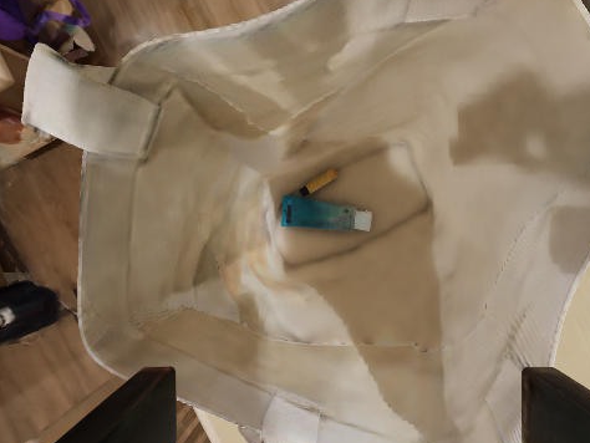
Query: Which is more close to camera, the blue squeeze tube at column 298, row 214 or pixel column 49, row 70?
Result: Pixel column 49, row 70.
Query: Compute the depth of pixel column 291, row 248 in camera coordinates.
Result: Approx. 473 mm.
Query: Can you tell me whether the cream tote bag at column 403, row 339 or pixel column 538, row 315 is closer to the camera?
Result: Pixel column 538, row 315.
Query: How far into the scene is pixel column 452, row 106, counting from the camera?
Result: Approx. 215 mm.
Query: I want to know how far pixel column 47, row 15 is from the camera.
Result: Approx. 1110 mm.
Query: Figure out whether pixel column 213, row 159 or pixel column 215, row 253 is nearer the camera.
Result: Pixel column 213, row 159.
